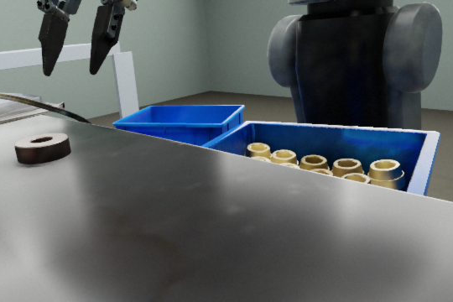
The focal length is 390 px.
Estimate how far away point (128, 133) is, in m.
0.35
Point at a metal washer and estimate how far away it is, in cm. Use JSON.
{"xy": [44, 148], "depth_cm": 28.2}
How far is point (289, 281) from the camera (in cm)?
13.2
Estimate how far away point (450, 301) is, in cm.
11.6
